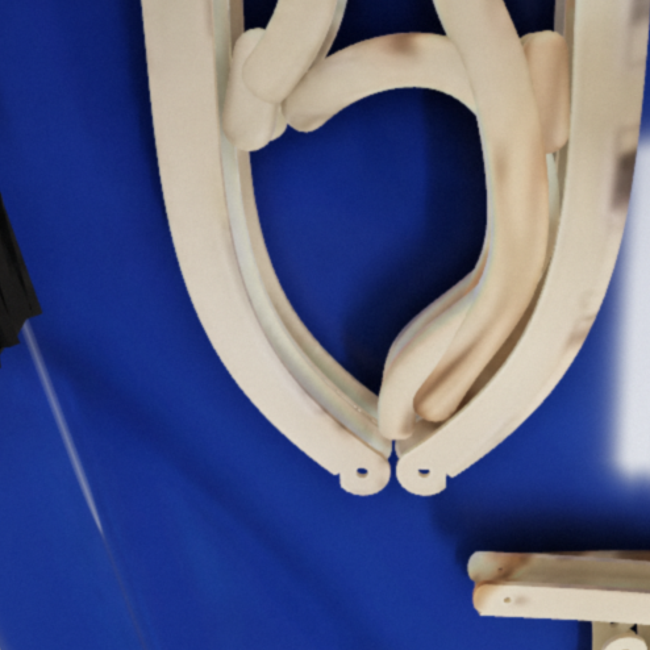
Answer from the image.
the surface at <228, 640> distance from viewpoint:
17 centimeters
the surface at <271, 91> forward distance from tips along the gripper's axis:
2 centimeters
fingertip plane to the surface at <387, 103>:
4 centimeters
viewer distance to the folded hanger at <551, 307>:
10 centimeters
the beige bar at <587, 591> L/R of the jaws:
right
